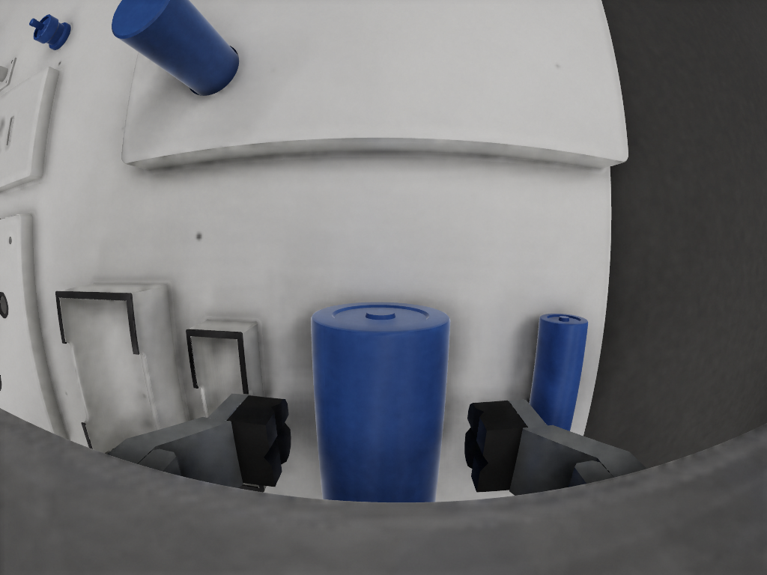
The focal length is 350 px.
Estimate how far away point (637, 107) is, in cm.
9.5
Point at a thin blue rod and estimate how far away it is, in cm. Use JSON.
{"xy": [558, 367], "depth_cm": 8.8}
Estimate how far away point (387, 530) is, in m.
0.03
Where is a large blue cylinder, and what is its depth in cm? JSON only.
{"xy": [392, 460], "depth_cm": 7.2}
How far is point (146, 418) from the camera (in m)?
0.11
